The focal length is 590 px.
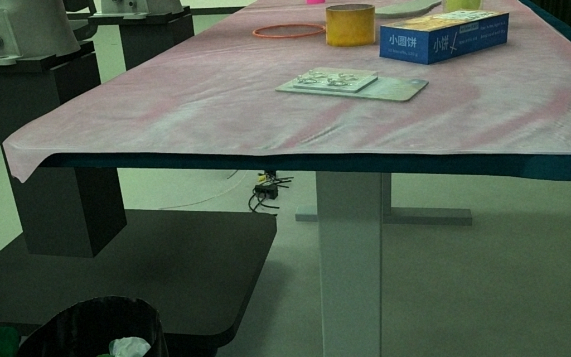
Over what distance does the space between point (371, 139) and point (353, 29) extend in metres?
0.467

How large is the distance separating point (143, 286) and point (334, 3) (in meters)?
0.874

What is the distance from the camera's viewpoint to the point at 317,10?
1.456 m

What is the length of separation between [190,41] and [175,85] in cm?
35.6

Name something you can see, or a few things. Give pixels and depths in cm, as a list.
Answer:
- orange ring [290,37]: 110.9 cm
- insole [414,8]: 130.4 cm

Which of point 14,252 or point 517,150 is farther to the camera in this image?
point 14,252

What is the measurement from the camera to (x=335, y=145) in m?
0.557

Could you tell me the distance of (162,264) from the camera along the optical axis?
147.2 centimetres

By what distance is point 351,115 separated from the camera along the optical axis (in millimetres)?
641

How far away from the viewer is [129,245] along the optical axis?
1576 millimetres

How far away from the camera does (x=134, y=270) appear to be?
145.2 centimetres

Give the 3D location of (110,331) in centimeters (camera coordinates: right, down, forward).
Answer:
(-33.2, 29.1, 112.6)

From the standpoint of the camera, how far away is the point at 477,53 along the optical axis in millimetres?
889

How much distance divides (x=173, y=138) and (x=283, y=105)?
15.1 cm

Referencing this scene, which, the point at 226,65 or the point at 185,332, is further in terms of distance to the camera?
the point at 185,332

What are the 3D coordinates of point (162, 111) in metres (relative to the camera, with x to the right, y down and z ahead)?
(-0.146, -0.080, 0.702)

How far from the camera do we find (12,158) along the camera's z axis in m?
0.624

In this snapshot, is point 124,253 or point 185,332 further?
point 124,253
